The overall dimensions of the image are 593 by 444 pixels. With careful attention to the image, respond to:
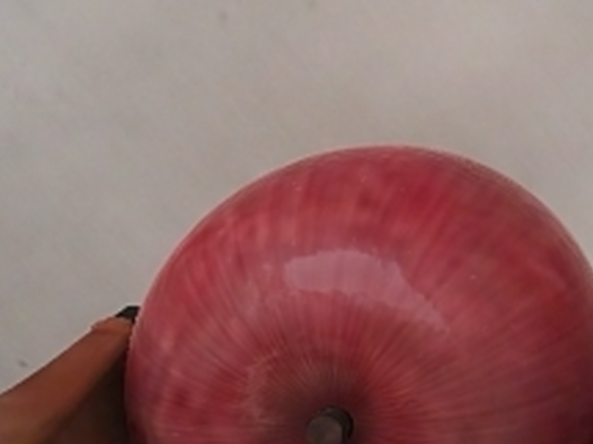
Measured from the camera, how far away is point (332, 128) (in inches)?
7.16

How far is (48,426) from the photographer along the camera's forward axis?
3.24 inches

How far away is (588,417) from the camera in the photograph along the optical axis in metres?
0.082

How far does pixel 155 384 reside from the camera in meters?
0.094

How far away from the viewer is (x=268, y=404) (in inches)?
3.55

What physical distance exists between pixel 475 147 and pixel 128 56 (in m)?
0.097

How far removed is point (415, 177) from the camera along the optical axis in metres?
0.091

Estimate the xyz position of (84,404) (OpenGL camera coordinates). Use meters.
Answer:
(-0.030, -0.026, -0.091)

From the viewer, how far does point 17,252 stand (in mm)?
195

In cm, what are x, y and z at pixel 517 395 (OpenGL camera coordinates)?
(2.6, -2.1, -7.9)

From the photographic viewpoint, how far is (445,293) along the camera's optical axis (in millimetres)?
81

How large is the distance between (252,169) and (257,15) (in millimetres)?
41
